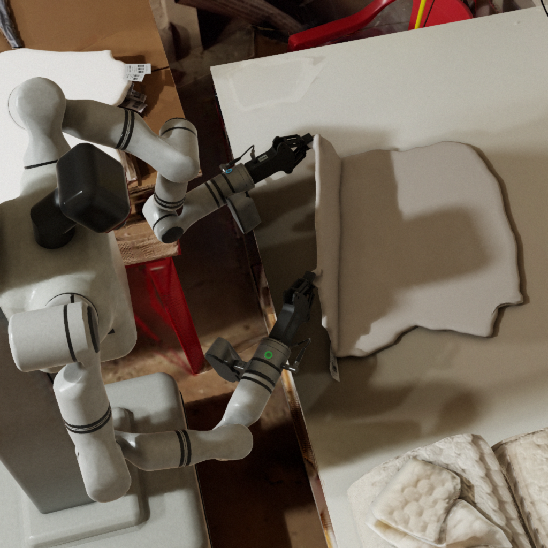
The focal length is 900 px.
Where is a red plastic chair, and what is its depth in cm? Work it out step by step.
Location: (339, 28)
Edge pixels: (287, 48), (386, 6)
Size in the image = sqrt((386 - 287)**2 + (48 - 6)**2) = 108 px
Real size ~ 30.4 cm
Depth = focal length * real size / size in the image = 900 * 30.4 / 108 = 253.3 cm
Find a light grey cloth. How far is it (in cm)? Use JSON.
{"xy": [379, 282], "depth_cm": 169.8}
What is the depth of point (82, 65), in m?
1.996
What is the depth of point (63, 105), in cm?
144.6
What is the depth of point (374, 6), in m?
2.564
